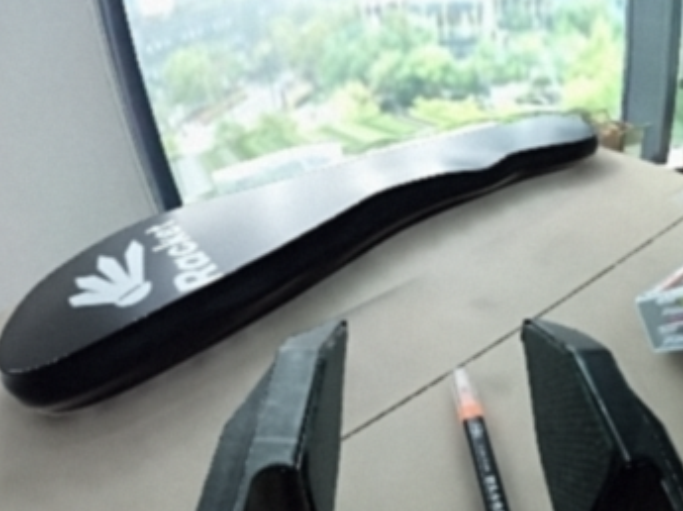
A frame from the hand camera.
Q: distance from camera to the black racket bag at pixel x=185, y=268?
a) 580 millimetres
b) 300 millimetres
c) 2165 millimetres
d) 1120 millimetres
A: b
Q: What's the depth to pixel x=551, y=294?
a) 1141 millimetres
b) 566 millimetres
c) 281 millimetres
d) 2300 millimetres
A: c
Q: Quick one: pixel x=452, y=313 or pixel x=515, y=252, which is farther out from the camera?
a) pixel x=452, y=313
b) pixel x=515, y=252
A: b
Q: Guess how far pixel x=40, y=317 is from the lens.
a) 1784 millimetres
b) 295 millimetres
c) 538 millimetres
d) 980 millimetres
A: b
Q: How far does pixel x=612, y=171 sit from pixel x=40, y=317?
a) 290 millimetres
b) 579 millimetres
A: b
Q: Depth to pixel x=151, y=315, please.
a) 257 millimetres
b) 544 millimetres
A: a
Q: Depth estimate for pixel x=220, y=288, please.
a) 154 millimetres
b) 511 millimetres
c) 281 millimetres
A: c
